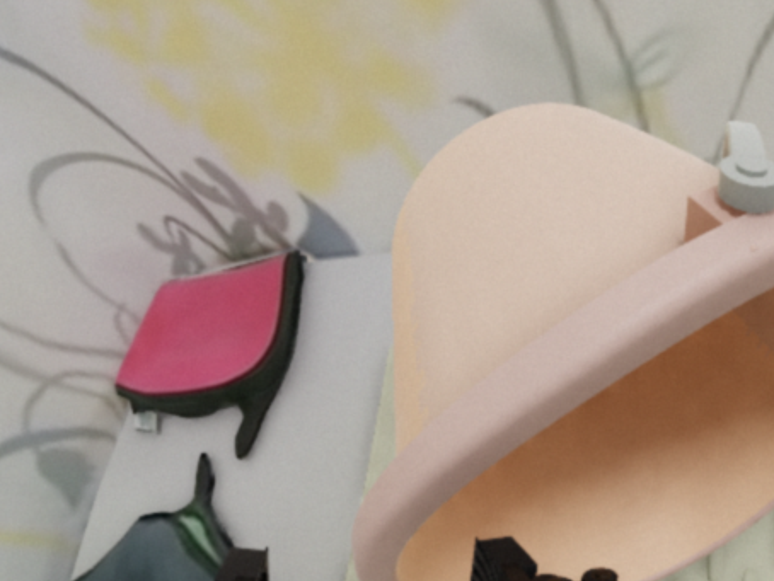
range to pixel 703,501: 0.144 m
pixel 626,379 L/R of the jaws: right
measured fingertip distance to pixel 698,341: 0.195 m
gripper line to pixel 626,379, vertical (wrist cam): up by 0.023 m
pixel 703,501 L-R distance from jaws: right by 0.157 m
